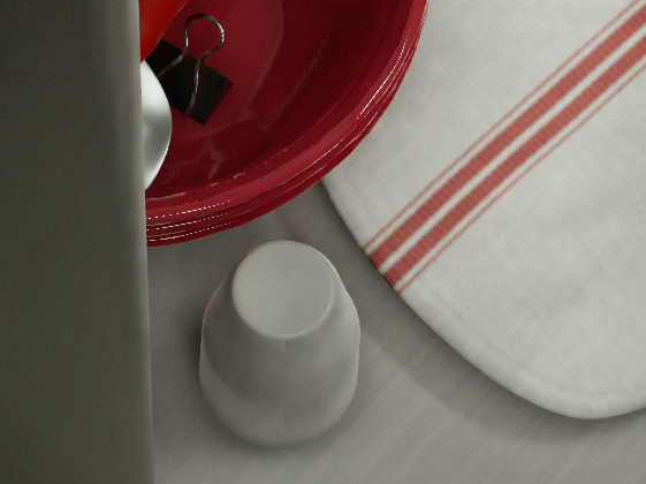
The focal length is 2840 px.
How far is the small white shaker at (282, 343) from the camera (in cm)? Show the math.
Actual size ~ 4.0 cm
Opposite edges: (201, 338), (359, 348)
Size in pixels = sqrt((359 - 201)**2 + (348 - 338)**2) = 158 px
Distance from the camera = focal length * actual size / size in pixels = 2840 * 4.0 / 158 = 71.9 cm
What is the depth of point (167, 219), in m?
0.689
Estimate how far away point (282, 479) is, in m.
0.742
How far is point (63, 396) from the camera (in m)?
0.343
